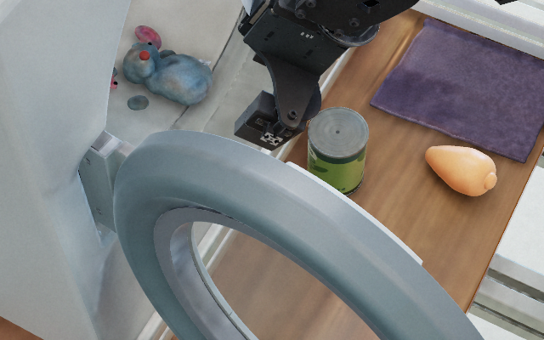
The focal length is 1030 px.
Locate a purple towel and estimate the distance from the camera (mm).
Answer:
(501, 94), 808 mm

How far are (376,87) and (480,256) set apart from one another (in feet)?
0.54

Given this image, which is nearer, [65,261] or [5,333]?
[65,261]

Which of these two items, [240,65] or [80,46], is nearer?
[80,46]

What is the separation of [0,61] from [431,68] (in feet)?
1.61

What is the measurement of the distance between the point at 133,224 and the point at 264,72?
0.808 feet

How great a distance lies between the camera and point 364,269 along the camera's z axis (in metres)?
0.38

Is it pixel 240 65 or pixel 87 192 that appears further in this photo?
pixel 240 65

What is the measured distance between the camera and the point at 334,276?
1.266 feet

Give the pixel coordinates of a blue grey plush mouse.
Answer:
(178, 79)

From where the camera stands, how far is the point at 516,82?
814 mm

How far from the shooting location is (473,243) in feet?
2.45

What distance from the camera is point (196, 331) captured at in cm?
55.4

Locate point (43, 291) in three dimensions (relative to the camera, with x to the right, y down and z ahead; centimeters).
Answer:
(-12.8, 6.9, 58.1)

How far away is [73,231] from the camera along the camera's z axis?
0.51m

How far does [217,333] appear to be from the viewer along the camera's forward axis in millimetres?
546

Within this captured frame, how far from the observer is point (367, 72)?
2.723 feet

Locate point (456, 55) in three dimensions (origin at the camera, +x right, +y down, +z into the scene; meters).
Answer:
(0.148, -0.092, 0.829)

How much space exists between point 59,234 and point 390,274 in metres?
0.19
